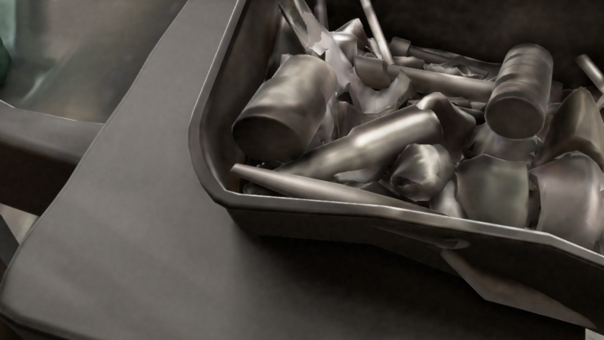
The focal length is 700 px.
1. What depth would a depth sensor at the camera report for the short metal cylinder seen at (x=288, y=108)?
19.4 cm
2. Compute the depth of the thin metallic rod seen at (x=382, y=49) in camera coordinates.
24.0 cm
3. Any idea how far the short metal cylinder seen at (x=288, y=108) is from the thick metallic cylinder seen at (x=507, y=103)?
5.9 cm
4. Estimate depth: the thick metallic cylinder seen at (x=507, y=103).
18.3 cm
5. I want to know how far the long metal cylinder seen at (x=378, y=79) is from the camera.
22.6 cm
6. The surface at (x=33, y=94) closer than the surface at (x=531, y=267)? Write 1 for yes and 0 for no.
0
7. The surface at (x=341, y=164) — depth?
19.7 cm
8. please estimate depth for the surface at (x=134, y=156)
24.3 cm
